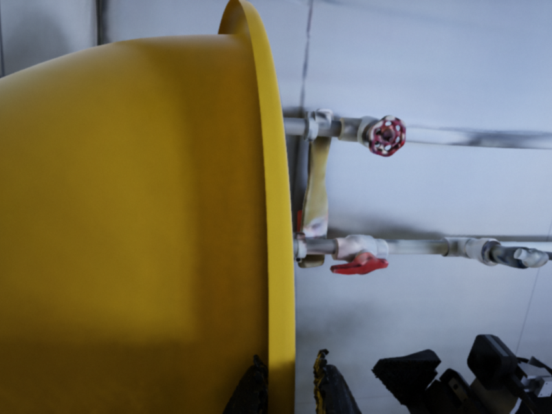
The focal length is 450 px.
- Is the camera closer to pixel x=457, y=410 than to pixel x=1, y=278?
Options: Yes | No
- No
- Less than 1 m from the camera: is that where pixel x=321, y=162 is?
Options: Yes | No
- Yes
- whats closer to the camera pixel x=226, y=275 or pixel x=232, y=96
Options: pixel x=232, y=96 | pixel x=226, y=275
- pixel x=226, y=275
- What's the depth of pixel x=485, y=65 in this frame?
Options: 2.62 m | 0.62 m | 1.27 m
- 0.62 m
